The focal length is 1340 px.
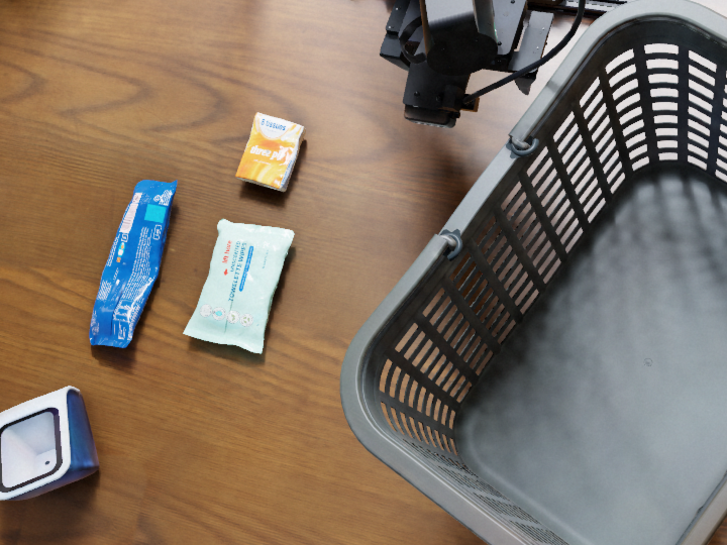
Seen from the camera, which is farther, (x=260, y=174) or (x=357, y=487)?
(x=260, y=174)

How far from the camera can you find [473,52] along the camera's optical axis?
1.065 meters

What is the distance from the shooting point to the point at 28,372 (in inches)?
56.43

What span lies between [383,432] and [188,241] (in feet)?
1.558

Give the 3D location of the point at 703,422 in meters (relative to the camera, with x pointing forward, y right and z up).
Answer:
(1.217, 0.307, -0.136)

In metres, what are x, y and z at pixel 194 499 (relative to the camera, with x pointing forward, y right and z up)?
(1.344, -0.171, -0.229)

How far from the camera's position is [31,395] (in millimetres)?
1425

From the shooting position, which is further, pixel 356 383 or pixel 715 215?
pixel 715 215

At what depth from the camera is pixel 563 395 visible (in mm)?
1256

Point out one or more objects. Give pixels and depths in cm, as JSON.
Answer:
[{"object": "blue packet", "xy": [152, 211], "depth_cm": 141.7}, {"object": "grey plastic basket", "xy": [601, 511], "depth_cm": 121.6}]

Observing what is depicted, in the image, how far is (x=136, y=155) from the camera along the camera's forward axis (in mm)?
1480

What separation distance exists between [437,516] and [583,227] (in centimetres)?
30.7

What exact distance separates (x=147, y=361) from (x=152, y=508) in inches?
6.09

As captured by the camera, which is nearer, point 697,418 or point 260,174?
point 697,418

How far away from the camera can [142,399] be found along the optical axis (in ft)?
4.564

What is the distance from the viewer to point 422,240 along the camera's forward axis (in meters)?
1.366

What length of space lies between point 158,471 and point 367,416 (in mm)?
404

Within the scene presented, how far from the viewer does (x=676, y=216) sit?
1280 millimetres
